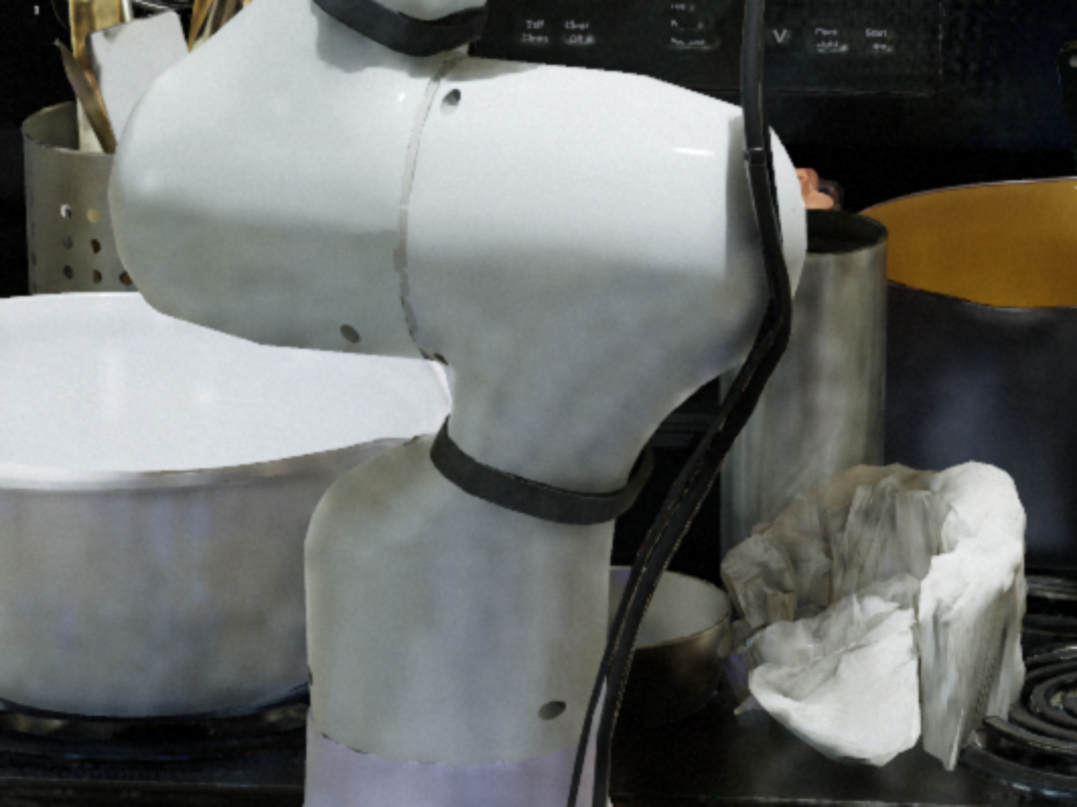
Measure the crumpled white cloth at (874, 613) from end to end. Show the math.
Physical size ≈ 13.2 cm
Opposite edges: (738, 611), (1022, 617)
Size in the image = sqrt((1022 - 738)^2 + (617 - 611)^2) = 284 px
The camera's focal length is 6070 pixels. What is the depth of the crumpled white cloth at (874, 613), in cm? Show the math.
Distance from the camera = focal length * physical size / size in the image = 6070 * 13.2 / 284 = 282.1 cm
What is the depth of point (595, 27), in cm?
305.3
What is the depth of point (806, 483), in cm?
275.7
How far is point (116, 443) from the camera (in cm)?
281.3
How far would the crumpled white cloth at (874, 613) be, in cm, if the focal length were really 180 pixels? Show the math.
Distance from the camera = focal length * physical size / size in the image = 180 * 13.2 / 284 = 8.4 cm
